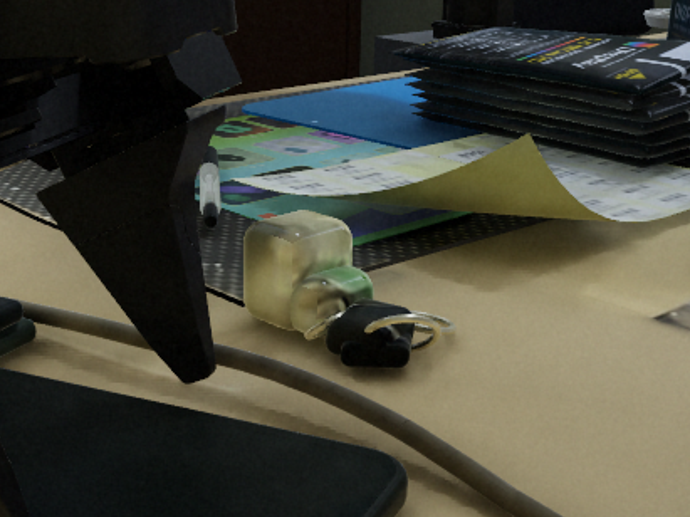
Estimate depth: the barcode label sheet @ (630, 190). Measure in centimeters. 61.5
please estimate depth for the spot at pixel (123, 36)
Measure in centimeters. 24.5
Please determine whether the spot at pixel (284, 490) is closer to the camera than the spot at pixel (558, 98). Yes
I want to know how far the spot at pixel (363, 316) is from the camera. Measure in centimeters. 41.1
What distance is the spot at pixel (358, 168) from the camera at, in centimeters? 64.5
Range to the spot at pixel (188, 314), in centimeters? 34.3
